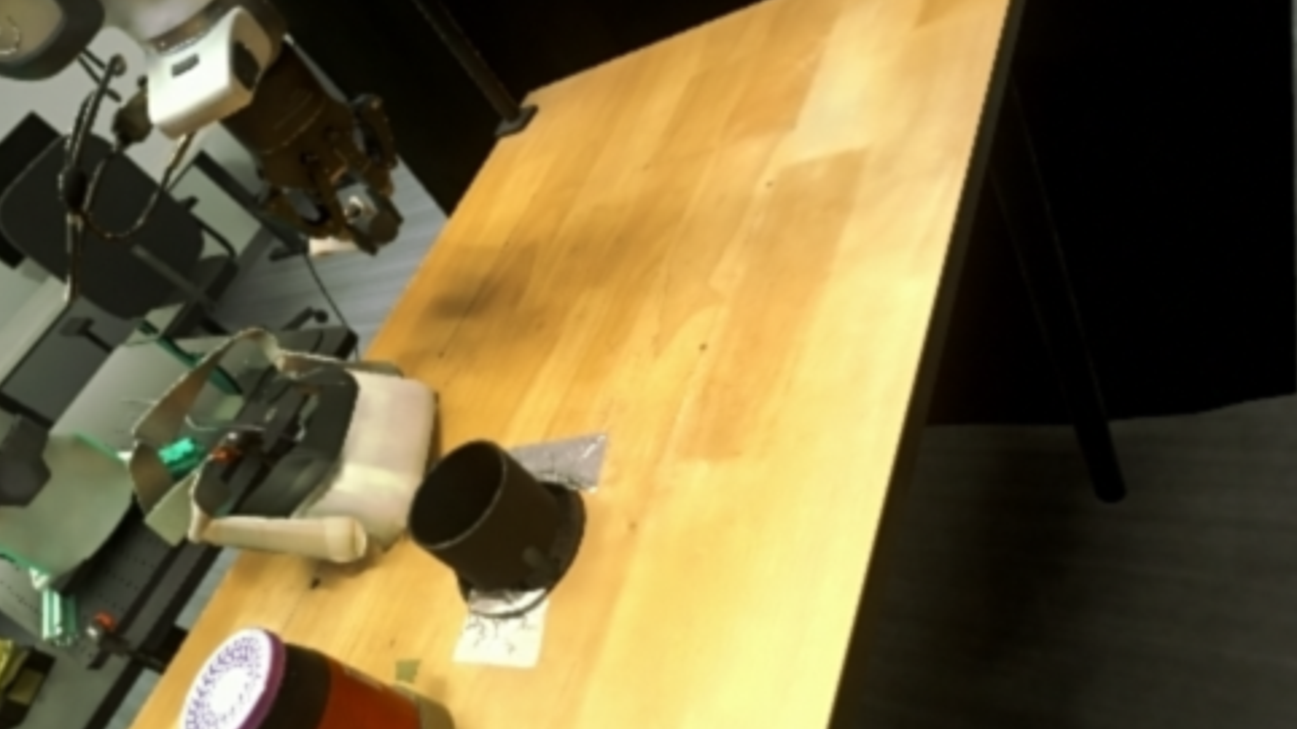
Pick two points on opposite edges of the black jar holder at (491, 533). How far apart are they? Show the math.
Actual size ≈ 16.3 cm
Edge pixels: (456, 661), (517, 447)
Size in pixels = √((517 − 456)² + (661 − 447)²) = 223 px
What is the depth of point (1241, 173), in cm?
86.1
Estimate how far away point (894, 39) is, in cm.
62.8
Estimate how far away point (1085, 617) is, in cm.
109.1
